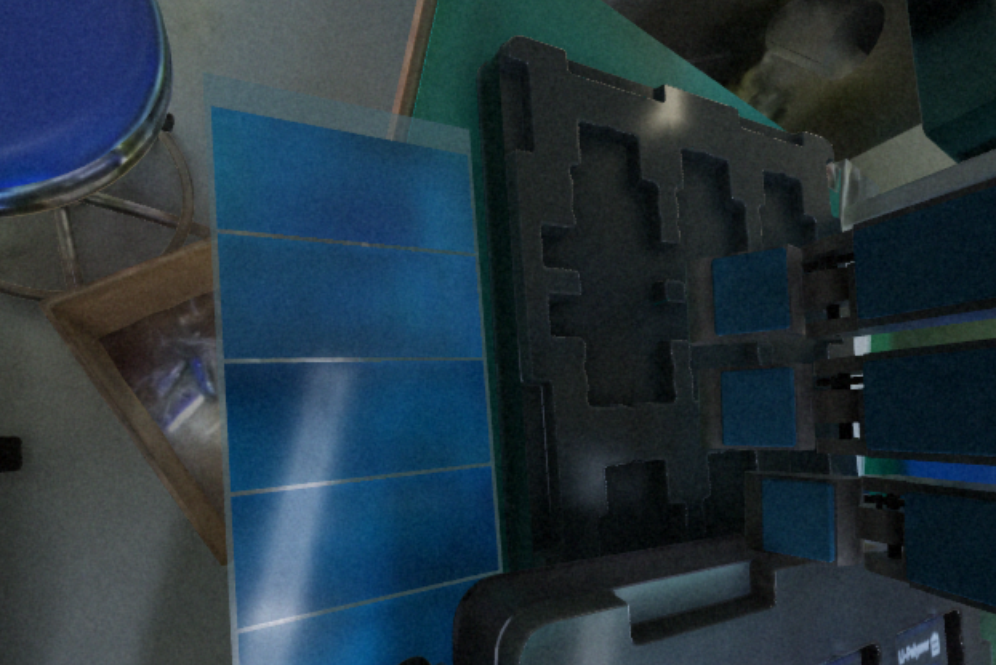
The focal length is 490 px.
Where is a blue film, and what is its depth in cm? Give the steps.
Location: (367, 519)
Opposite edges: (233, 562), (496, 531)
Size in pixels = sqrt((496 - 233)^2 + (562 - 531)^2) = 265 px
Physical size ≈ 9.6 cm
Depth = focal length * physical size / size in pixels = 490 * 9.6 / 265 = 17.8 cm
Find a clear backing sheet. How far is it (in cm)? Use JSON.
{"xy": [265, 104], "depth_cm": 17.5}
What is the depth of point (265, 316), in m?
0.169
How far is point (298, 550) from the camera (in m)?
0.168
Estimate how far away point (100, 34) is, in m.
0.402
